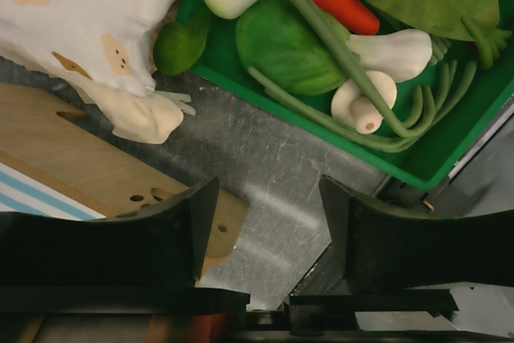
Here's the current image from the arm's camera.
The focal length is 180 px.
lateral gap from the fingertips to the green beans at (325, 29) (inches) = right by 2.3
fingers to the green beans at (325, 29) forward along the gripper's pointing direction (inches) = 5.7
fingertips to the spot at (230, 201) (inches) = 6.9
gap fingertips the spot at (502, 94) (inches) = 11.0
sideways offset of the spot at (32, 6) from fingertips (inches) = left by 7.5
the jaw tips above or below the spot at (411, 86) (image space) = below
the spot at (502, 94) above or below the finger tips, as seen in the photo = above
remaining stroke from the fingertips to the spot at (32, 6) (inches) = 4.5
